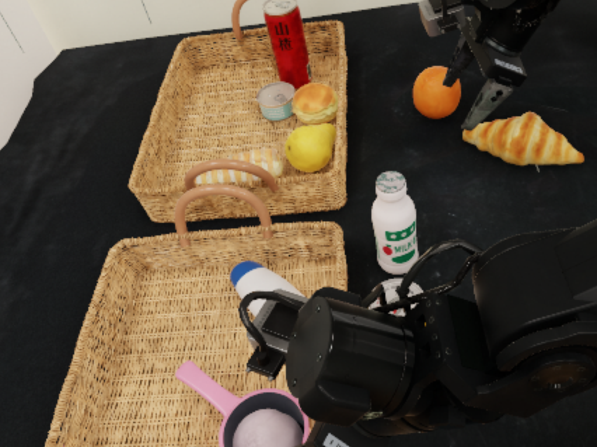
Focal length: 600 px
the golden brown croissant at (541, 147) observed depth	31 inches
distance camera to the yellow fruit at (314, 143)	32 inches
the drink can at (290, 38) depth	36 inches
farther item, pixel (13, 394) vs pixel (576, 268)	Pixel (13, 394)
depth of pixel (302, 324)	14 inches
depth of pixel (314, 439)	16 inches
